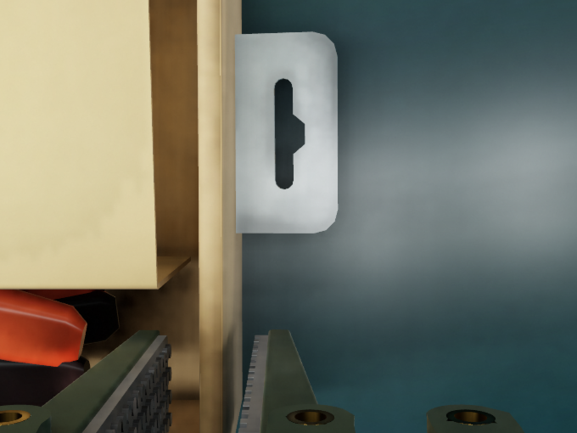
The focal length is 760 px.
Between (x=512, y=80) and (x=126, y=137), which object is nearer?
(x=126, y=137)

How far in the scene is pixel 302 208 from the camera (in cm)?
19.3

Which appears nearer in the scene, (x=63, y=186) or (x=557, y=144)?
(x=63, y=186)

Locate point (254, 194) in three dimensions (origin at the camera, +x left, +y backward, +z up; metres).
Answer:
(0.009, -0.194, 0.006)

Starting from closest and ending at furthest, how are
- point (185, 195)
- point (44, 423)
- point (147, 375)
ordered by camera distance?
point (44, 423) → point (147, 375) → point (185, 195)

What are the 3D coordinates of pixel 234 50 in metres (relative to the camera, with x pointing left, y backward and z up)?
(0.013, -0.191, 0.041)

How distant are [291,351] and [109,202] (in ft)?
0.162

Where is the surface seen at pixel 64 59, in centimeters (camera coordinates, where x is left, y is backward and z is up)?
(4.7, -15.9, 3.3)

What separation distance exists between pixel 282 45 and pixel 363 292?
0.076 meters

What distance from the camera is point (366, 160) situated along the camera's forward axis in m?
0.221

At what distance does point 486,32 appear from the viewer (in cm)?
21.9

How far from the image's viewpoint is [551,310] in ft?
0.732

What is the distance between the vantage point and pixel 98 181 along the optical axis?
0.160 meters

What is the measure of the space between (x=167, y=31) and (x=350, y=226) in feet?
0.250

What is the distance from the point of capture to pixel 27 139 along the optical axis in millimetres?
159

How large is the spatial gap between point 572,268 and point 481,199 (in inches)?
1.32

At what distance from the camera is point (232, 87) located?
0.606 ft

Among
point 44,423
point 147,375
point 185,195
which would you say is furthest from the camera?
point 185,195

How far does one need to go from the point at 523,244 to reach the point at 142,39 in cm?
12.6

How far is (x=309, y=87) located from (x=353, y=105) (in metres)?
0.032

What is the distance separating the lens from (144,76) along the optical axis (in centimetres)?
15.9

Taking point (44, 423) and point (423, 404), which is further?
point (423, 404)

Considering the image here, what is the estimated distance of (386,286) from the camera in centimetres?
22.2
